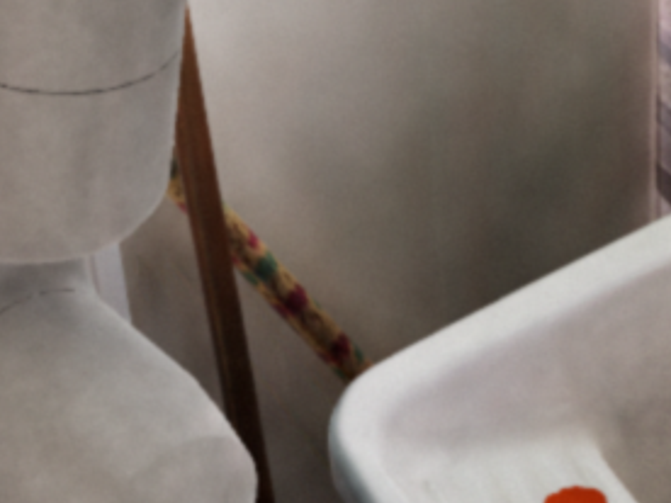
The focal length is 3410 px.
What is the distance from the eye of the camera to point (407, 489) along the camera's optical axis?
1973 millimetres

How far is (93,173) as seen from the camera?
54.48 inches

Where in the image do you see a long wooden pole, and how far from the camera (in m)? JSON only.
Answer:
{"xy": [193, 130], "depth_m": 2.007}

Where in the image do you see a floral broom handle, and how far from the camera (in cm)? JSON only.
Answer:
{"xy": [241, 251], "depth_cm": 211.5}

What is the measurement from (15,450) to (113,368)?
0.054m

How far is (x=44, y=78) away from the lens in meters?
1.352

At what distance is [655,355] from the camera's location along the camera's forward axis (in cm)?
209.0

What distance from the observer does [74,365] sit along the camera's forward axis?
144.5 cm

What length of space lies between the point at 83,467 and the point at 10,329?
8.1 cm

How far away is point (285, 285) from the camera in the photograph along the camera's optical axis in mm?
2157

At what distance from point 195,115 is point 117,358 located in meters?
0.566

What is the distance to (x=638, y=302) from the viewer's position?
205.9 centimetres

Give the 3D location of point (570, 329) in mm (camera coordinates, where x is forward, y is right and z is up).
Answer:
(2040, 141, -47)

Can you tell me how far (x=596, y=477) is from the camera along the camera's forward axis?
2.041 metres

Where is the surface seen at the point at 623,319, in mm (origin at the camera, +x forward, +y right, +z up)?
(2060, 174, -41)

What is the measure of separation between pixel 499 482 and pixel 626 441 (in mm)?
132
